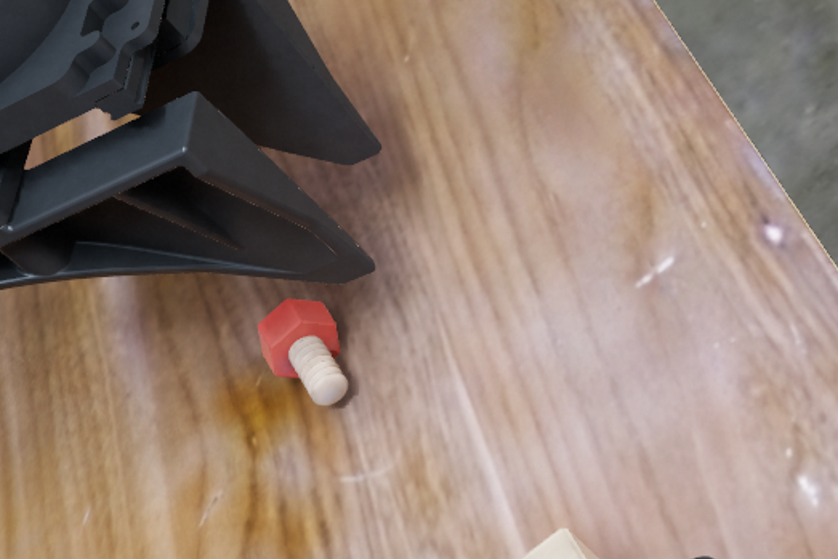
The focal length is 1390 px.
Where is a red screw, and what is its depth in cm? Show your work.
Location: (294, 327)
Edges: (266, 360), (339, 345)
Size in pixels = √((339 − 266)² + (360 − 345)²) = 75 px
True size ≈ 2.3 cm
Distance from the camera = focal length × true size / size in pixels = 1390 × 2.3 / 75 = 42.6 cm
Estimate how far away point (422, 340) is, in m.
0.427
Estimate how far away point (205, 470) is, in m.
0.441
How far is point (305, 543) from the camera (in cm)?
40.4
